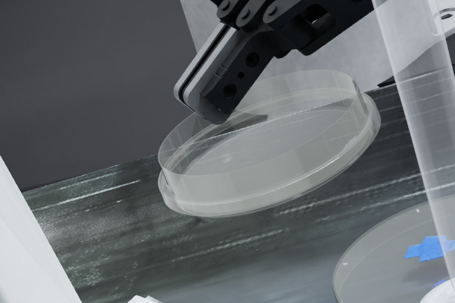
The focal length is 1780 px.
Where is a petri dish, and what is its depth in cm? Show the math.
Pixel: (254, 174)
Opposite edges: (161, 196), (368, 95)
Size in pixels = √((368 − 161)² + (196 − 95)²) = 230 px
Real size ≈ 9.3 cm
Depth = focal length × real size ÷ size in pixels = 1780 × 9.3 ÷ 230 = 72.0 cm
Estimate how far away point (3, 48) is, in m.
1.770
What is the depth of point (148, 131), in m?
1.458
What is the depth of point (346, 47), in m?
1.076
